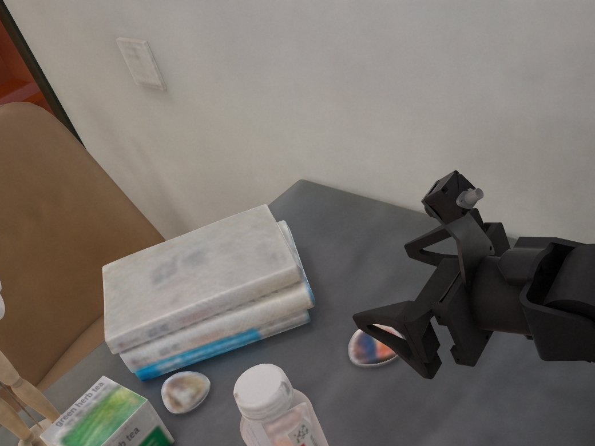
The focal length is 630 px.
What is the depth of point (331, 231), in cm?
91.4
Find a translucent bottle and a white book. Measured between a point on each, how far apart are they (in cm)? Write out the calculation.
Translucent bottle: pixel (297, 437), depth ≈ 46.9 cm
White book: pixel (149, 305), depth ≈ 74.5 cm
Offset in the image plane ≈ 21.9 cm
Depth offset = 74.5 - 46.9 = 27.6 cm
Distance = sqrt(offset in the image plane^2 + depth offset^2) = sqrt(21.9^2 + 27.6^2) = 35.2 cm
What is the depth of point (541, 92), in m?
0.674
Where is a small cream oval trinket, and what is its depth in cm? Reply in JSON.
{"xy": [190, 393], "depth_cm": 73.0}
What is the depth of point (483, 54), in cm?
68.9
